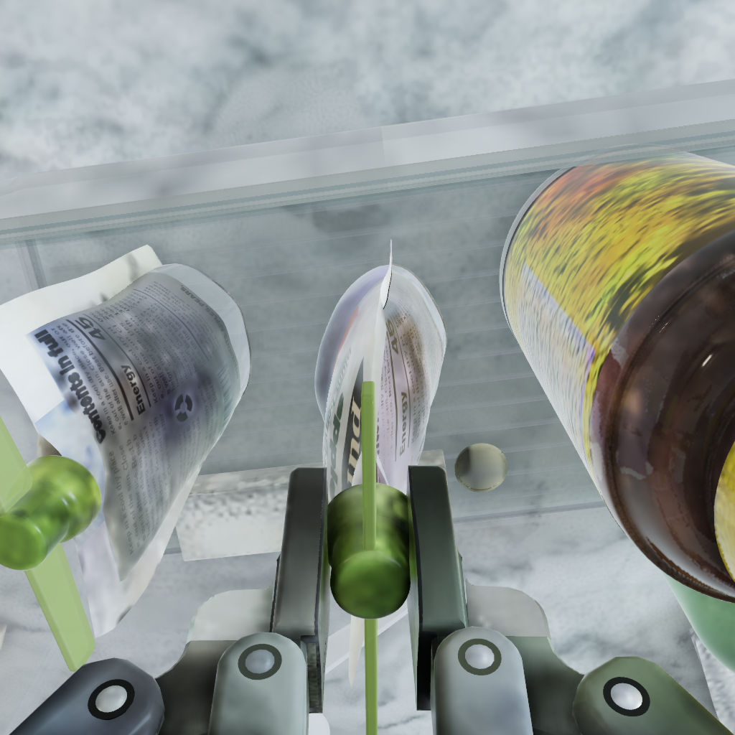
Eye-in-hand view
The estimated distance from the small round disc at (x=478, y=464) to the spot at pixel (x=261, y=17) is 16.3 centimetres.
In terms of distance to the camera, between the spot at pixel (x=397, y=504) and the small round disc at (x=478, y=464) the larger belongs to the small round disc at (x=478, y=464).
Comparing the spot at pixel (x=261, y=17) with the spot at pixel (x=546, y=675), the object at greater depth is the spot at pixel (x=261, y=17).
